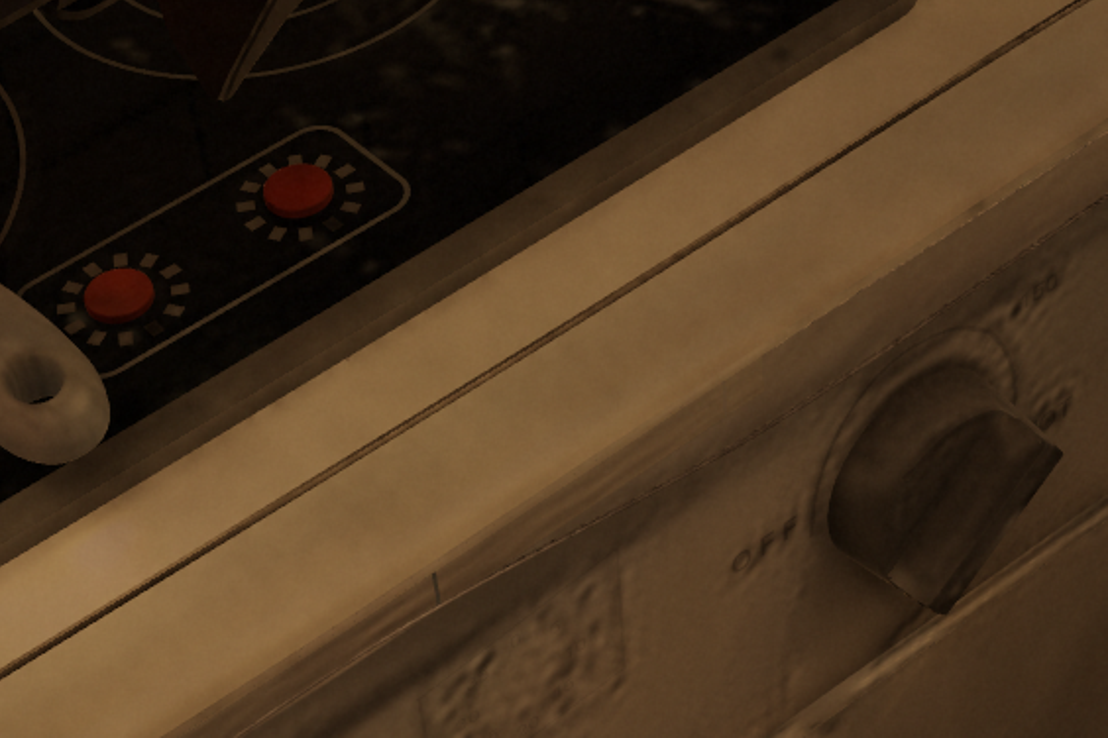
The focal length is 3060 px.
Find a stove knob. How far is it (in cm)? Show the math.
Location: (934, 509)
Edges: (870, 570), (1000, 392)
Span in the image = √((1000 - 870)² + (570 - 392)²) = 220 px
Real span ≈ 3.8 cm
Depth = focal length · real span / span in the image = 3060 · 3.8 / 220 = 52.9 cm
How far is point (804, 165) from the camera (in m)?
0.513
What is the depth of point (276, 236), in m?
0.511
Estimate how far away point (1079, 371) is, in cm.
56.4
